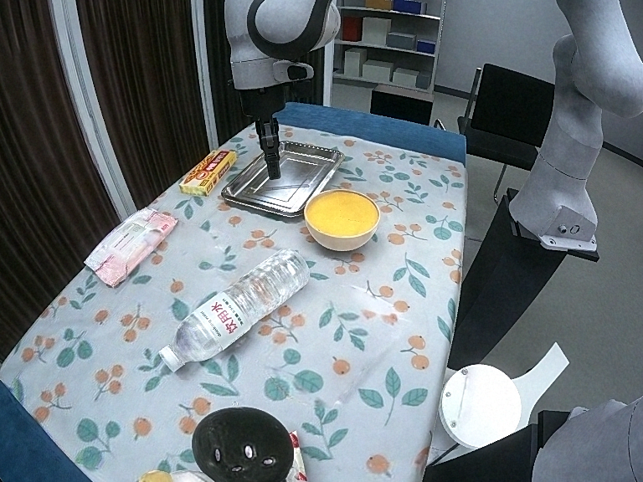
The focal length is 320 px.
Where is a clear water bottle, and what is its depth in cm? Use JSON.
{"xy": [198, 341], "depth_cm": 32.6}
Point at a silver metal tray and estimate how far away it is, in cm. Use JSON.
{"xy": [304, 161], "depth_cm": 69.3}
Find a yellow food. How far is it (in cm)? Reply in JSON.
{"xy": [316, 217], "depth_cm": 48.8}
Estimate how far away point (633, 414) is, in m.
0.152
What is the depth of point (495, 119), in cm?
113.4
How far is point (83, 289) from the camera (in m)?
0.426
